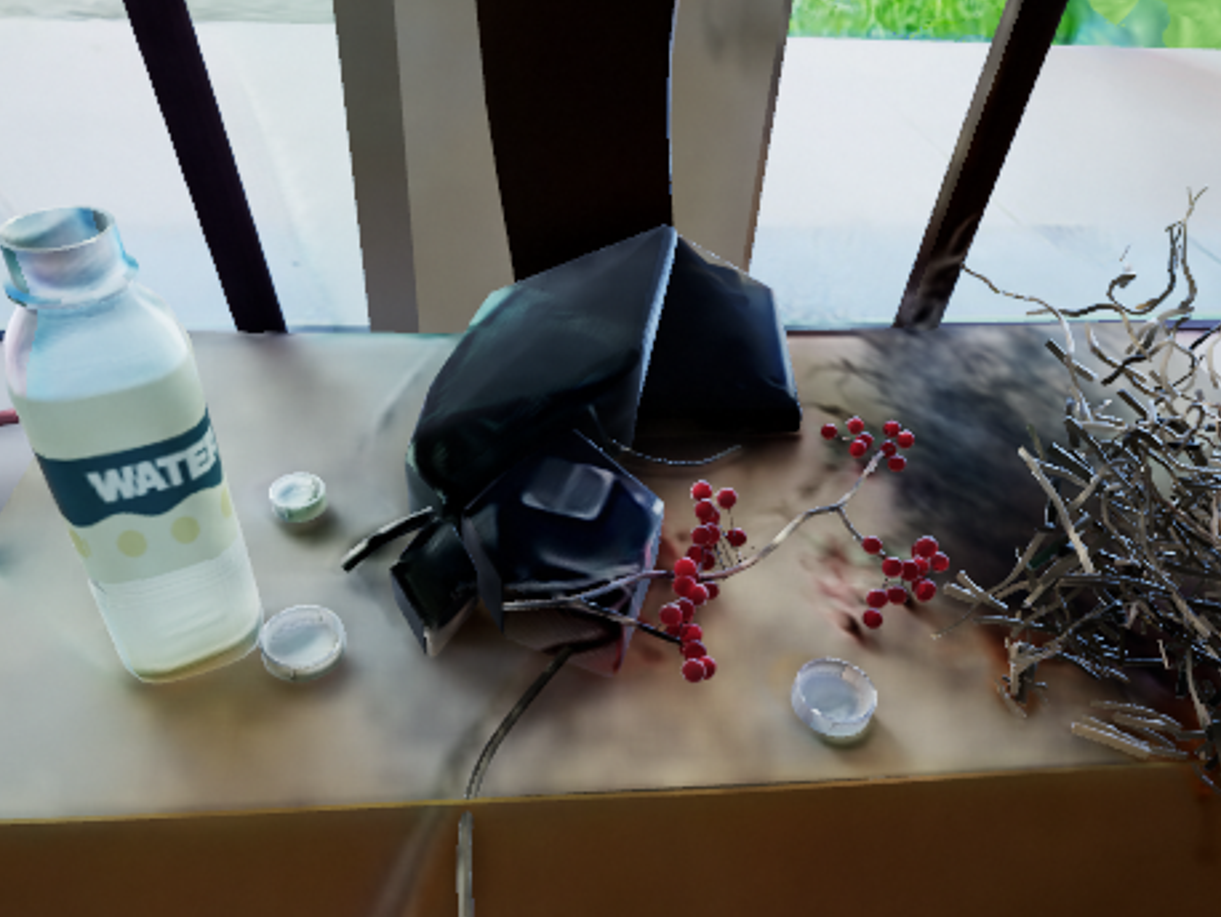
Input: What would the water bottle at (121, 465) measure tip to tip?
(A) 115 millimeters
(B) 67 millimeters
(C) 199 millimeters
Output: C
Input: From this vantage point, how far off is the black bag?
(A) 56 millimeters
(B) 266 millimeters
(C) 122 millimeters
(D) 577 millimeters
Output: D
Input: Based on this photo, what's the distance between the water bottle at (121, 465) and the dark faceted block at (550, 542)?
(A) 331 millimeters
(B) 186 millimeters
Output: B
